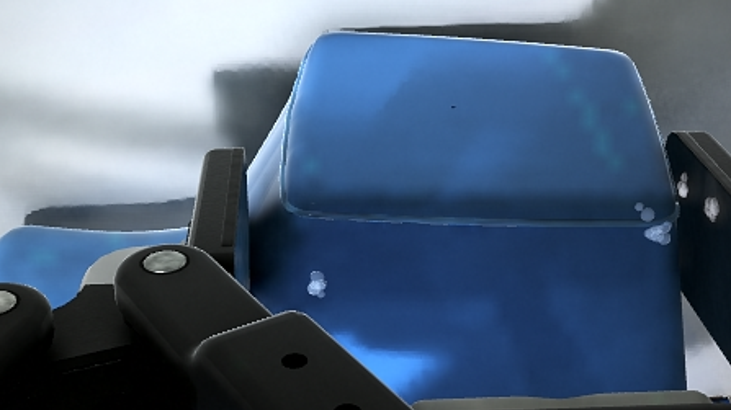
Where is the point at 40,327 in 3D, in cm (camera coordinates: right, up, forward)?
(-3.5, -1.3, 11.1)

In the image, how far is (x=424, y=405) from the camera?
0.102 metres

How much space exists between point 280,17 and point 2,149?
5.8 cm

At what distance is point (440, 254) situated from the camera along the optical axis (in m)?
0.151

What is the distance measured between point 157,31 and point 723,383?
215mm

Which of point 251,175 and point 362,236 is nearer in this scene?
point 362,236

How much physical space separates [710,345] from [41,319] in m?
0.229

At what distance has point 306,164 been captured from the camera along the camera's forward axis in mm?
152

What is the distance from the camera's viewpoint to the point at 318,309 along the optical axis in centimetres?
15.7

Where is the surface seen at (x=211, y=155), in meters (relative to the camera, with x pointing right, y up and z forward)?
(-0.023, 0.007, 0.156)

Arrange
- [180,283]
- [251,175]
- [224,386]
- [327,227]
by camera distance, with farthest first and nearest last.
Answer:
[251,175] > [327,227] > [180,283] > [224,386]

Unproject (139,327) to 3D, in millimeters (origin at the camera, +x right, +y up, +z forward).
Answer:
(-25, -13, 113)

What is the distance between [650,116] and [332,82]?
5.1 centimetres

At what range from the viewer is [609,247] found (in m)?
0.151

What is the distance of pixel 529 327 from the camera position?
0.157 metres

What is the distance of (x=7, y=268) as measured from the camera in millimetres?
186

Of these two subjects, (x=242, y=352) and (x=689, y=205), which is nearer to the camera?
(x=242, y=352)

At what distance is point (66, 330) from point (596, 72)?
99 mm

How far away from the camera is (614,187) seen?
0.492ft

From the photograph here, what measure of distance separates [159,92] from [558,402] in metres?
0.110

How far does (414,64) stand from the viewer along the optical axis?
175mm

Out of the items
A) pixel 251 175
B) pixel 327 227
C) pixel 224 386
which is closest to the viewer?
pixel 224 386
